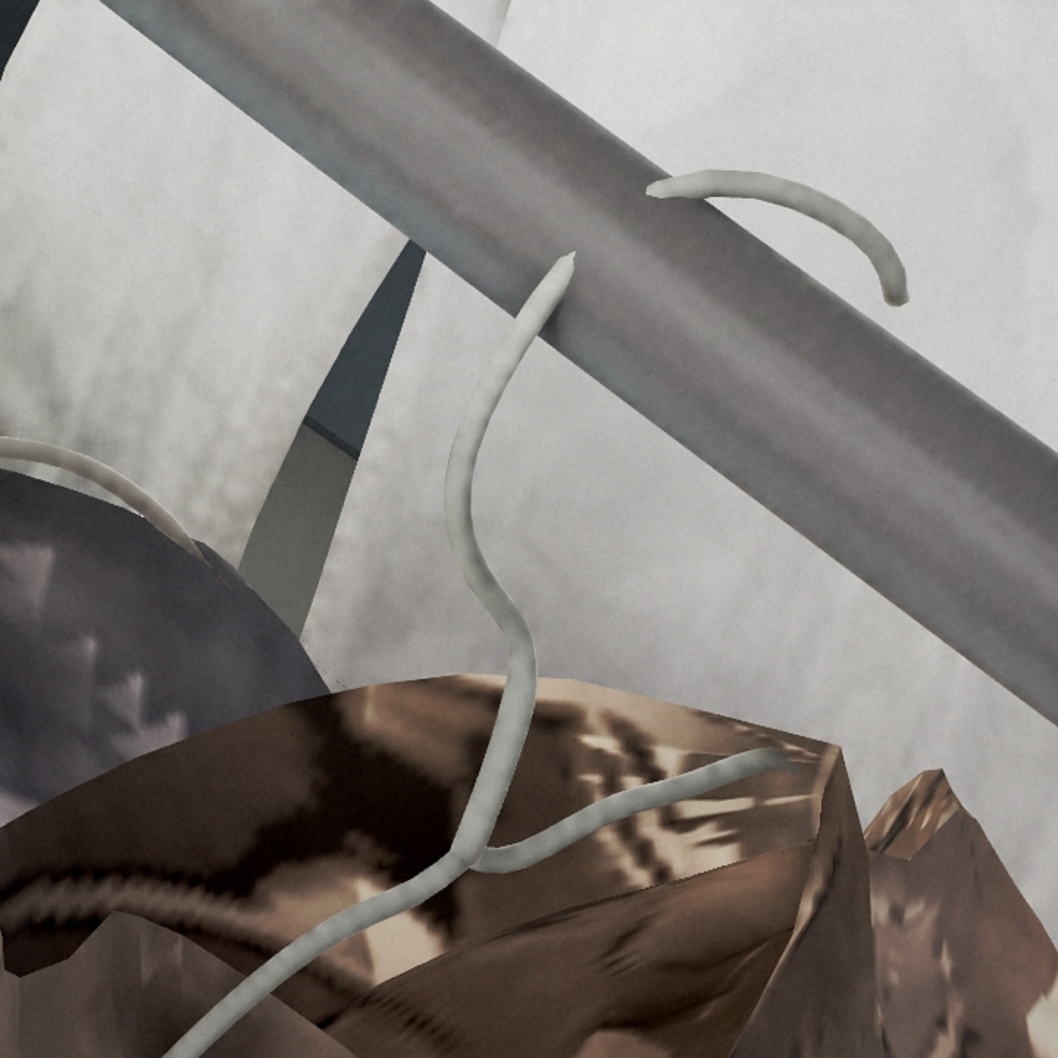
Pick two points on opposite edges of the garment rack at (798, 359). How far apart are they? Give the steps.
Real size ~ 2.2 cm
Edges: (623, 400), (749, 231)
Apparent size = sqrt((749 - 623)**2 + (400 - 231)**2) = 211 px
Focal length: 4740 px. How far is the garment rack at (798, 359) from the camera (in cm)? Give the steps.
Depth = focal length * real size / apparent size = 4740 * 2.2 / 211 = 49.4 cm
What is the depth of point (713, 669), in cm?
96.5
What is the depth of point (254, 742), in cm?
60.2
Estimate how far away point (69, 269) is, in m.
1.00
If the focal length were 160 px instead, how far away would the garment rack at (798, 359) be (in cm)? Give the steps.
Depth = focal length * real size / apparent size = 160 * 2.2 / 211 = 1.7 cm
